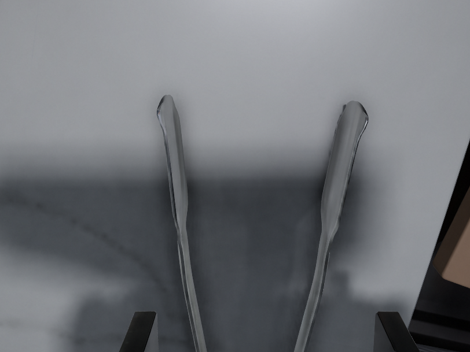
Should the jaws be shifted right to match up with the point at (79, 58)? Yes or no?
No.

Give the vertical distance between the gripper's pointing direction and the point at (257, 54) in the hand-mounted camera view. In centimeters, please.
8.9 centimetres up.

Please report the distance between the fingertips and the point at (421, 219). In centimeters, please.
8.8 centimetres.

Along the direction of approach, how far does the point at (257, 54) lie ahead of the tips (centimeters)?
5.0 centimetres.

